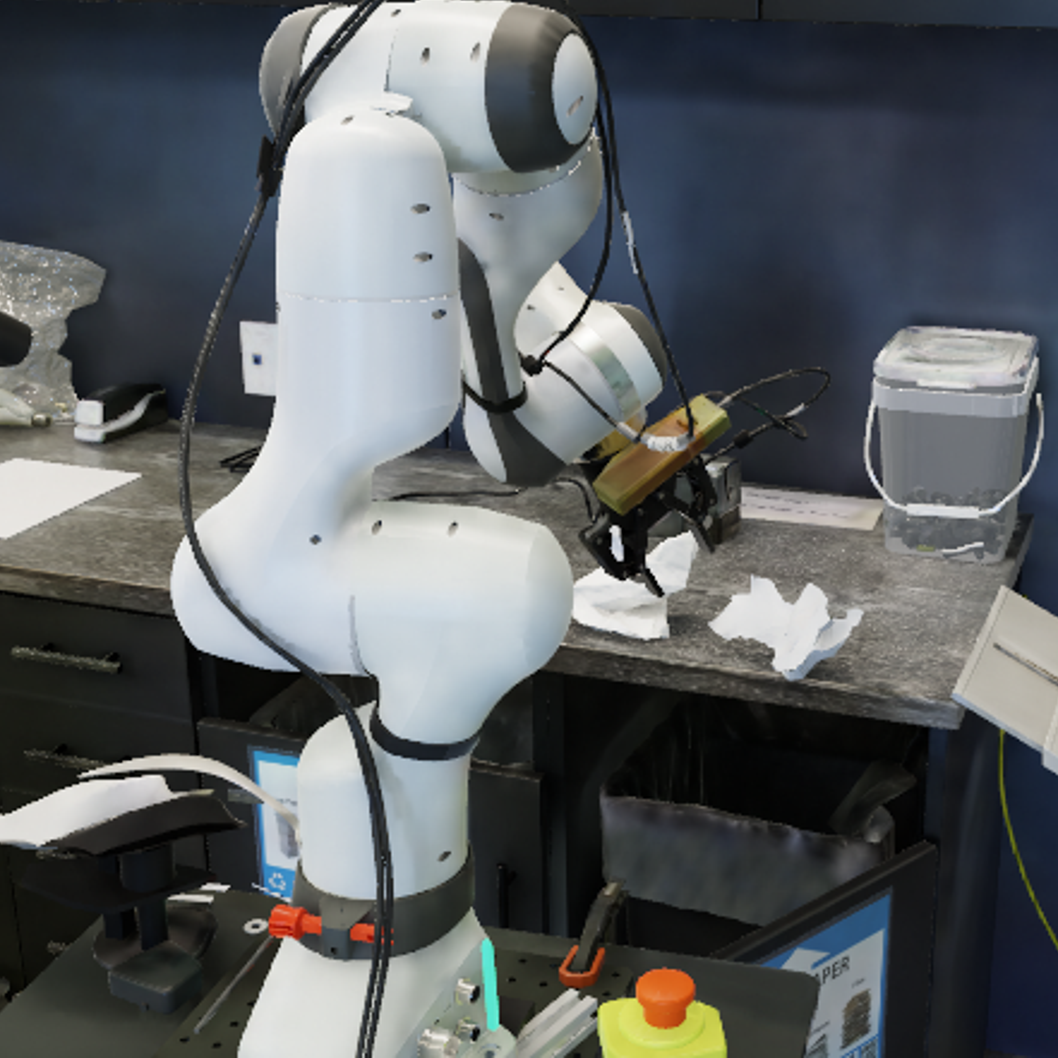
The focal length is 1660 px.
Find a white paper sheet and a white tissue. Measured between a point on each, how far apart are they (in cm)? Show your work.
White paper sheet: at (10, 495), depth ~ 227.6 cm
White tissue: at (812, 636), depth ~ 172.6 cm
Difference across the image ~ 107.9 cm
Depth difference = 227.6 - 172.6 = 55.0 cm
Straight-line distance = sqrt(difference across the image**2 + depth difference**2) = sqrt(107.9**2 + 55.0**2) = 121.1 cm
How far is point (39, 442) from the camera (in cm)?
252.4
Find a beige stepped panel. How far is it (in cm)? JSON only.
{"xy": [996, 684], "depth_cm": 161.7}
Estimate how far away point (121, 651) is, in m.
2.033
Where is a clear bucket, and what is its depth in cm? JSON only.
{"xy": [941, 485], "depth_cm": 206.0}
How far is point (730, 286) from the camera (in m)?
2.315
